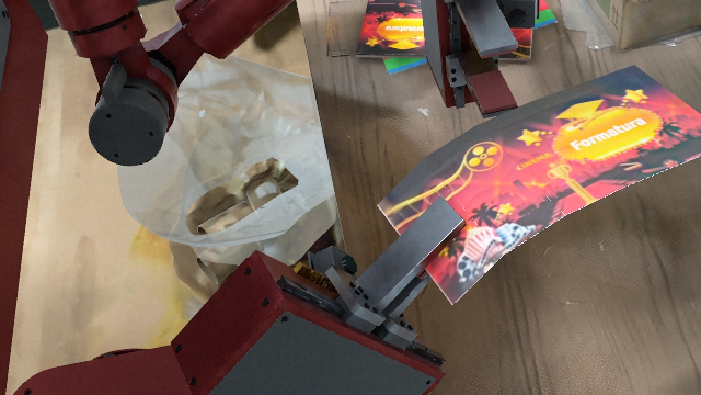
**Question:** How far is point (627, 97) from me, looking through this camera?
A: 75.6 centimeters
B: 51.0 centimeters
C: 112.1 centimeters
**Answer:** B: 51.0 centimeters

**Question:** Say the depth of point (662, 316).
A: 112.3 centimeters
B: 72.8 centimeters
C: 47.1 centimeters
D: 173.4 centimeters
**Answer:** B: 72.8 centimeters

**Question:** delta depth point (623, 333) vs point (697, 122)?
A: 11.2 centimeters
B: 2.5 centimeters
C: 23.8 centimeters
D: 5.3 centimeters
**Answer:** C: 23.8 centimeters

**Question:** Assess if point (233, 317) is at a larger distance from the camera than point (548, 63).
A: No
B: Yes
**Answer:** A: No

**Question:** Find the distance between point (30, 240) and the camera.
A: 183.4 centimeters
B: 113.9 centimeters
C: 295.1 centimeters
**Answer:** A: 183.4 centimeters

**Question:** What's the as-the-crow-flies distance from point (548, 63) to point (697, 122)?
A: 81.7 centimeters
B: 44.0 centimeters
C: 282.2 centimeters
D: 151.9 centimeters
**Answer:** B: 44.0 centimeters

